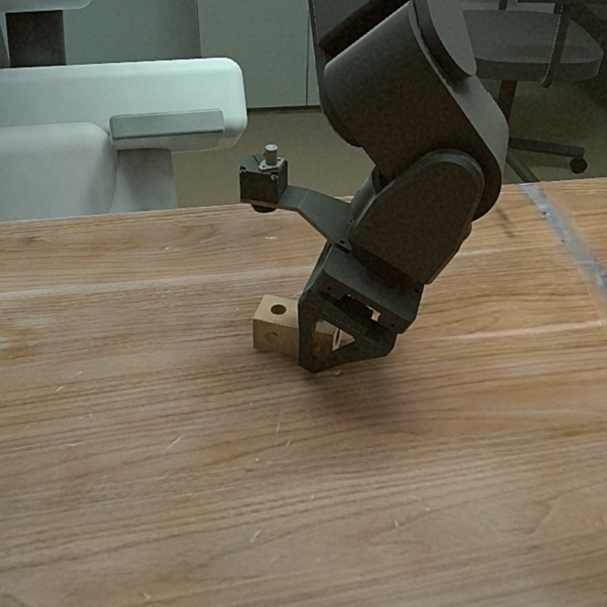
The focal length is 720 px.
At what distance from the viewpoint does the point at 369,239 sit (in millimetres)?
421

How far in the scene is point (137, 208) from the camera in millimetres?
945

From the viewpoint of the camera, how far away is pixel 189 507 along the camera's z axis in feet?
1.410

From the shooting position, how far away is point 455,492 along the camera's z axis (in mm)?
441

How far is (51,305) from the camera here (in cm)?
57.2

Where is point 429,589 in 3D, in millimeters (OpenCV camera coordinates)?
(69, 156, 391)

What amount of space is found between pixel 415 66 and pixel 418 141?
0.040m

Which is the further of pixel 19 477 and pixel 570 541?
pixel 19 477

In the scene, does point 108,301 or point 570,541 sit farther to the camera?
point 108,301

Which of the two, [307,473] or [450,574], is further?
[307,473]

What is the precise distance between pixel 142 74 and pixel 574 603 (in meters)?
0.783

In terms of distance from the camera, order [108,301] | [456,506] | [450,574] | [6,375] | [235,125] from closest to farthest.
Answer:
1. [450,574]
2. [456,506]
3. [6,375]
4. [108,301]
5. [235,125]

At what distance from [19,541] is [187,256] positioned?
287 mm

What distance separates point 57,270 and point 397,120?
34.9cm

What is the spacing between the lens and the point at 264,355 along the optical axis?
1.747 ft

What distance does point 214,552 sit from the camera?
0.407 m

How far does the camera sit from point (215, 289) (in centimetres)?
59.2

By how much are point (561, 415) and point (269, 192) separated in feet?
0.820

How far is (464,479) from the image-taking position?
17.65 inches

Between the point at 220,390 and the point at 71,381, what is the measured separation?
0.345ft

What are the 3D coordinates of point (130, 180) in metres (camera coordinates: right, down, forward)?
(-0.225, -0.159, 0.940)

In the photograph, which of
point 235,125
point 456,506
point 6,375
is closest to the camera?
point 456,506

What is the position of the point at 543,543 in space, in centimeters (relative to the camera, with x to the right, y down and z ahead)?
(13.9, 13.9, 41.4)
